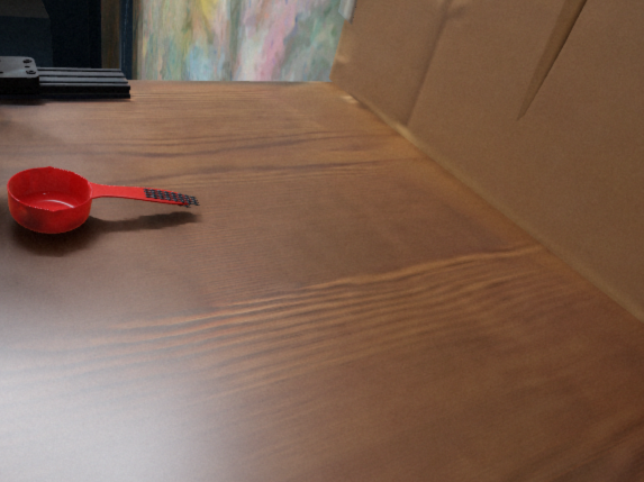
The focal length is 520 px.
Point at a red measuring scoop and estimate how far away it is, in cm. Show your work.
Position in the image: (56, 211)
Edge pixels: (9, 204), (161, 189)
Apparent size = sqrt((161 - 9)^2 + (204 - 189)^2) = 153 px
Real size ≈ 12.5 cm
Depth = focal length * real size / apparent size = 520 * 12.5 / 153 = 42.5 cm
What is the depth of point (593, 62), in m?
0.50
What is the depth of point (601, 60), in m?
0.49
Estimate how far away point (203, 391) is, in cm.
33.3
